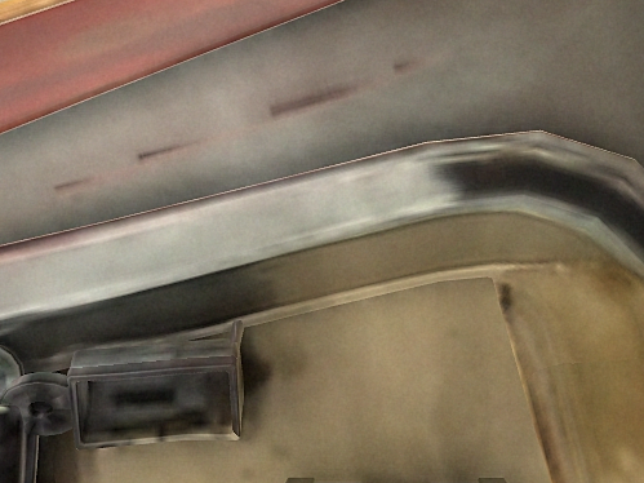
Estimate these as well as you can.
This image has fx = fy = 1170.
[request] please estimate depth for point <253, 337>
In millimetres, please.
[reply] 202
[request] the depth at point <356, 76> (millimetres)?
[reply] 199
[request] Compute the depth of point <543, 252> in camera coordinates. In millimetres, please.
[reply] 188
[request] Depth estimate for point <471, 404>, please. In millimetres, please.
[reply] 200
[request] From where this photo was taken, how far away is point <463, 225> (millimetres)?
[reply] 185
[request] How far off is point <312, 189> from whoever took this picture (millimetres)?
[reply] 181
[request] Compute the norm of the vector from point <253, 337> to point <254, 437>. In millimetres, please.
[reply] 17
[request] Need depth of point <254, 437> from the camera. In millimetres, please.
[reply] 205
